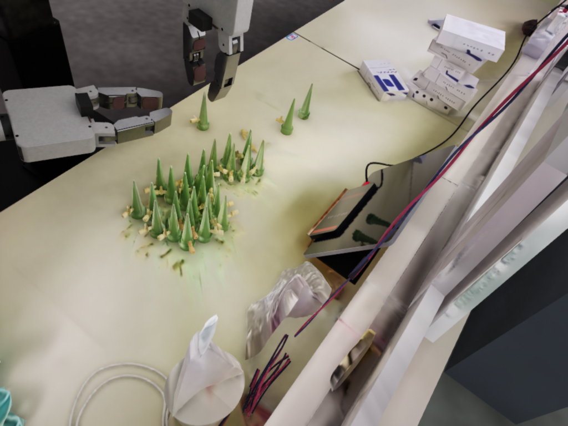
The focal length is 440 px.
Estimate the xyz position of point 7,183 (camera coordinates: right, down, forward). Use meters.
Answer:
(-0.880, -0.093, 1.388)

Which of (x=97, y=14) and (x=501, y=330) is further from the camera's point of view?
(x=97, y=14)

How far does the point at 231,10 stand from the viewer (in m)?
0.759

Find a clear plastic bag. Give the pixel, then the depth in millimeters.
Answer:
(298,292), 652 millimeters

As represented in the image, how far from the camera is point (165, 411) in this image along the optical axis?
2.118ft

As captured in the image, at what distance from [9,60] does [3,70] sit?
0.065m

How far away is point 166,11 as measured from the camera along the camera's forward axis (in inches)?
101.59

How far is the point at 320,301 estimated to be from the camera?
69.0 cm

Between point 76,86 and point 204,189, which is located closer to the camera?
point 204,189

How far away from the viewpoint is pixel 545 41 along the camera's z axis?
1.230 metres

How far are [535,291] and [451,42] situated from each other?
0.740m

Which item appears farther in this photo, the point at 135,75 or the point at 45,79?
the point at 135,75

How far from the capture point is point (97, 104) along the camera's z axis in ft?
2.936

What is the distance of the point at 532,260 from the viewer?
4.772 ft

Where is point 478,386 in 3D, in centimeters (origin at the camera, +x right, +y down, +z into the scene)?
(66.5, 59.5, 149.2)

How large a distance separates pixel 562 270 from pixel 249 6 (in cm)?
104.4

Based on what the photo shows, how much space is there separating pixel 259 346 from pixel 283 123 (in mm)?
561

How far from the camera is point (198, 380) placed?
1.686 ft
